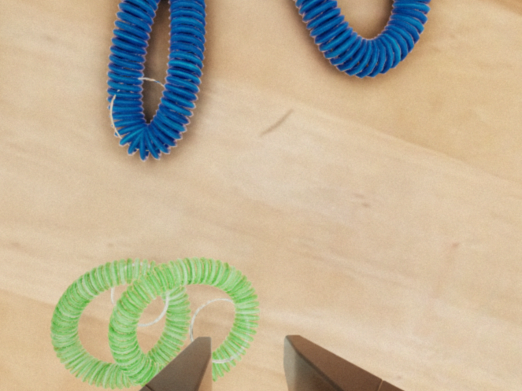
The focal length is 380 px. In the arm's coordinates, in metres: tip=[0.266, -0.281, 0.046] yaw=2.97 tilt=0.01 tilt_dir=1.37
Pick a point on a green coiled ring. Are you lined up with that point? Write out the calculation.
Green coiled ring: pixel (238, 283)
Spot straight below the gripper: (241, 323)
Gap right in the image ≈ -0.001 m
Gap up in the image ≈ 0.014 m
Image right, in the arm's axes = (cos(yaw), sin(yaw)) = (cos(2.97), sin(2.97)) = (-0.985, 0.171)
Image up, in the arm's axes = (-sin(yaw), cos(yaw)) = (-0.171, -0.985)
Move = gap right × image right + gap up × image up = -0.001 × (-0.985, 0.171) + 0.014 × (-0.171, -0.985) = (-0.001, -0.014) m
New position = tip + move = (0.266, -0.281) + (-0.001, -0.014) = (0.265, -0.295) m
Distance to move = √((-0.001)² + (-0.014)²) = 0.014 m
Lined up (within 0.02 m)? 0.014 < 0.02, so yes
